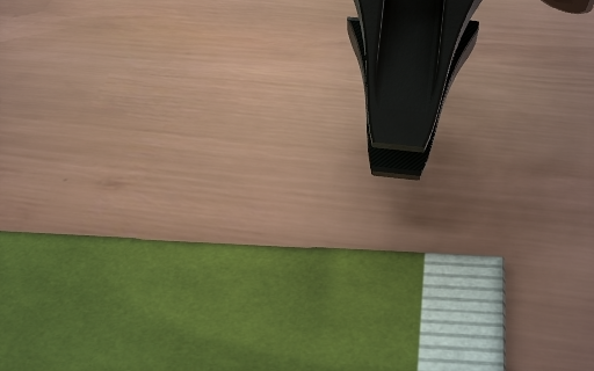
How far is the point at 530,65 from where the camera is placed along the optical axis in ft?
2.301

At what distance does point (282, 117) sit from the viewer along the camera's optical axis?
66.9cm

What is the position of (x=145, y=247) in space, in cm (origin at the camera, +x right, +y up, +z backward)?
(-6.2, -2.6, -58.3)

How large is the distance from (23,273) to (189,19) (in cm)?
22.2

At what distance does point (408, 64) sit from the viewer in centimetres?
54.9

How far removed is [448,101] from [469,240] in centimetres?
10.7

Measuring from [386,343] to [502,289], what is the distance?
0.056 m

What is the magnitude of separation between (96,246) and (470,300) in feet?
0.510

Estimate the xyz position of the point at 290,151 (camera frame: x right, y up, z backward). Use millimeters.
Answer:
(-3, 16, -646)

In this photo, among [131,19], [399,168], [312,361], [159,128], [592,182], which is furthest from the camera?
[131,19]

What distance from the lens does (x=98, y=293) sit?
0.560 m

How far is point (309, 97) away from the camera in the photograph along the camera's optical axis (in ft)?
2.239

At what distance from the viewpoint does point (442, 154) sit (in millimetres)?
641

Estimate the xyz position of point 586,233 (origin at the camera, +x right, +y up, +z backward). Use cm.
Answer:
(12.1, -2.0, -59.1)

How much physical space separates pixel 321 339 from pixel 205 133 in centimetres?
15.8

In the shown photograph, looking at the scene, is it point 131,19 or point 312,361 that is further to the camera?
point 131,19

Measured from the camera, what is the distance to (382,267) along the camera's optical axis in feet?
1.866

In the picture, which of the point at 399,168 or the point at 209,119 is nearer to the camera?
the point at 399,168

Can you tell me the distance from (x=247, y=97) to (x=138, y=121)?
5.4 cm

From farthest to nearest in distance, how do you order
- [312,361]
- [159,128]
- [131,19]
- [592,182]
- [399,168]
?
[131,19]
[159,128]
[592,182]
[399,168]
[312,361]

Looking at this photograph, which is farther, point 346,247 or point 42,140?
point 42,140

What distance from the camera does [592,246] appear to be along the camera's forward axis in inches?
23.01

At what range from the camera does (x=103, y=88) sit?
0.694 metres
